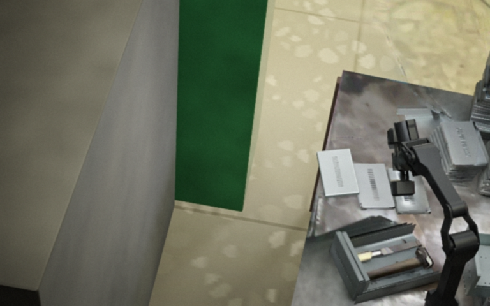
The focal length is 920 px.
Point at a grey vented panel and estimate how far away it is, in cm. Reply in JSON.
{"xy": [323, 160], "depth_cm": 285.6}
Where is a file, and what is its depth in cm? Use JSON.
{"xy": [387, 250], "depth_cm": 266.5}
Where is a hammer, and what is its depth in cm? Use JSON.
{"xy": [423, 261], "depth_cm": 263.2}
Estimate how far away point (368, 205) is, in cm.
276.5
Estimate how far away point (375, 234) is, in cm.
266.0
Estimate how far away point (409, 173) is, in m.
2.863
